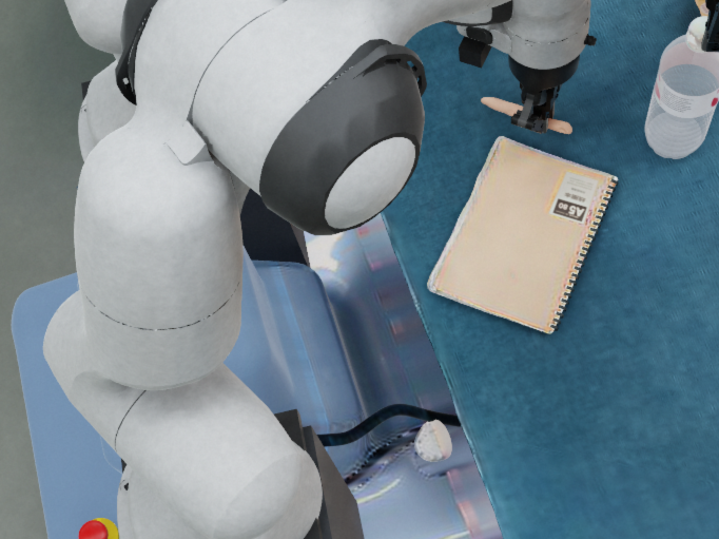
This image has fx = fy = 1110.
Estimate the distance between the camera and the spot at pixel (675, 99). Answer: Roughly 118.5 cm.
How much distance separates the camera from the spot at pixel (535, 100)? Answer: Roughly 120.5 cm.
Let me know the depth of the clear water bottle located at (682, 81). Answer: Roughly 115.5 cm.
